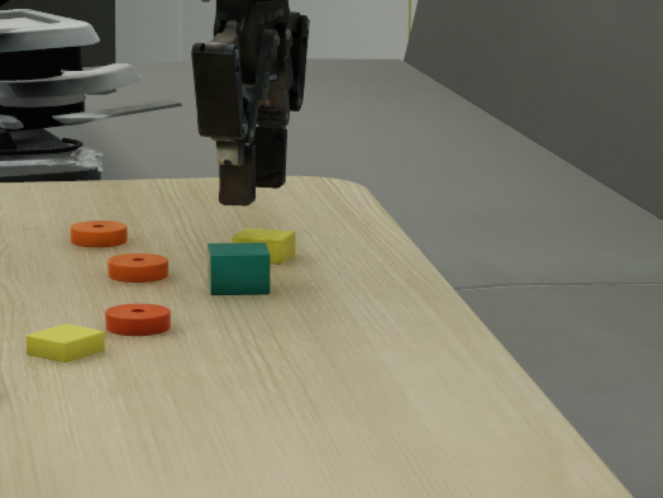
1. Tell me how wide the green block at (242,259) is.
4 cm
